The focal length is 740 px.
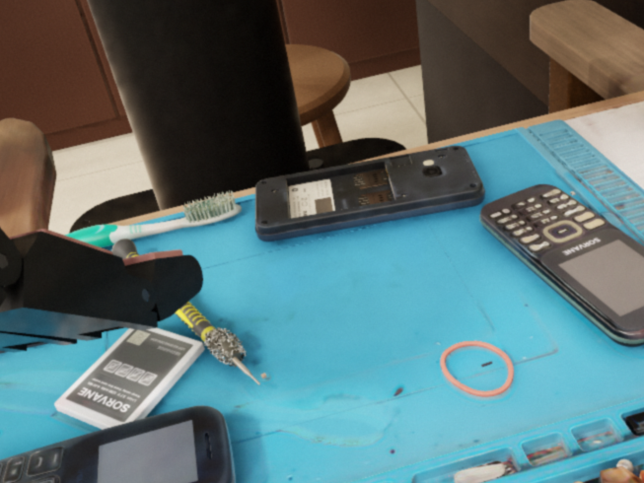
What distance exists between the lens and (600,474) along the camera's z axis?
244 mm

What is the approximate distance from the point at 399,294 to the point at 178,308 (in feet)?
0.424

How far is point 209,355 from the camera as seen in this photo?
1.098 ft

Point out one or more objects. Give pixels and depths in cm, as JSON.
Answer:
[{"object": "grey phone battery", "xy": [110, 392], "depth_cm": 31.7}, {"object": "toothbrush", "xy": [215, 205], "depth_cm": 41.5}, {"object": "screwdriver", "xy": [225, 346], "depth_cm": 32.3}, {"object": "orange rubber band", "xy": [443, 367], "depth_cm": 30.3}]

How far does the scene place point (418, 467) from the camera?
26.3 cm

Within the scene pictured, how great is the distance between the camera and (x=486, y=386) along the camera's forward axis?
0.966 ft

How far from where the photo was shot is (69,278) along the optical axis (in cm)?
20.3

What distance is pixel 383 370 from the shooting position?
1.019 feet

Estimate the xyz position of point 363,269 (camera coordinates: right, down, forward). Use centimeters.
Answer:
(2.1, 1.4, 36.7)

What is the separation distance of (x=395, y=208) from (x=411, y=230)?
0.046 feet

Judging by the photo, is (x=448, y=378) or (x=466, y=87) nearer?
(x=448, y=378)

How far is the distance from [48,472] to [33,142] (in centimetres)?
39.9

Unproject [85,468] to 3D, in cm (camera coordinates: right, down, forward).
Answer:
(-8.7, 8.4, 27.3)

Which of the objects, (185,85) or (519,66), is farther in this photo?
(519,66)

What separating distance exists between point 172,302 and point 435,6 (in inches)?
38.36

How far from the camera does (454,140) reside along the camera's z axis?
0.456 m

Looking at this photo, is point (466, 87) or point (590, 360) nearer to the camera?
point (590, 360)

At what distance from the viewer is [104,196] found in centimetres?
202.8
